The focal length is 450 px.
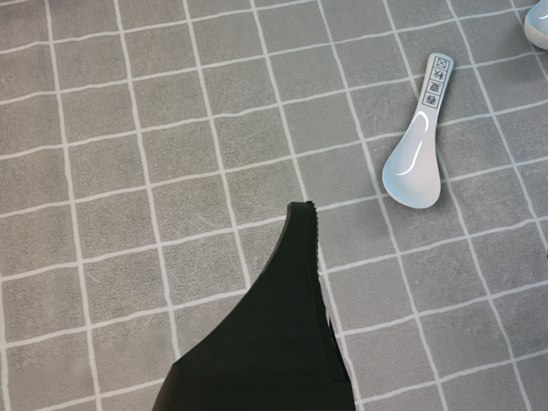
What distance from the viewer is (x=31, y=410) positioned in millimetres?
245

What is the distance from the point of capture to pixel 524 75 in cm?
31.7

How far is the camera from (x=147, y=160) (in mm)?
287

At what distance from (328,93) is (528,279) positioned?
0.574 ft

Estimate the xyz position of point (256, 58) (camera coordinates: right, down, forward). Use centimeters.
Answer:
(-1.2, -10.2, 31.1)

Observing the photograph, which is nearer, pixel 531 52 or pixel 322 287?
pixel 322 287

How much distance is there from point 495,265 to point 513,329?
39mm

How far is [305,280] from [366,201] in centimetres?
21.4

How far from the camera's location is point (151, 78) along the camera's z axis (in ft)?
0.99

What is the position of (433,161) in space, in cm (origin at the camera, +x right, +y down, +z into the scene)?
(10.3, -2.8, 28.6)

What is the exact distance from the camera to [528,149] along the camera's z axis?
0.30 metres

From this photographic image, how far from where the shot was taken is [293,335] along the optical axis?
64 millimetres

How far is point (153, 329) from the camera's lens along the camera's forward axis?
0.26 m

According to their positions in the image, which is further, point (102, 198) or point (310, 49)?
point (310, 49)

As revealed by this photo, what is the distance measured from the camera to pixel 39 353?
0.25 m

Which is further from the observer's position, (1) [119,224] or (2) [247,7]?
(2) [247,7]

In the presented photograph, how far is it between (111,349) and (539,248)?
10.60 inches
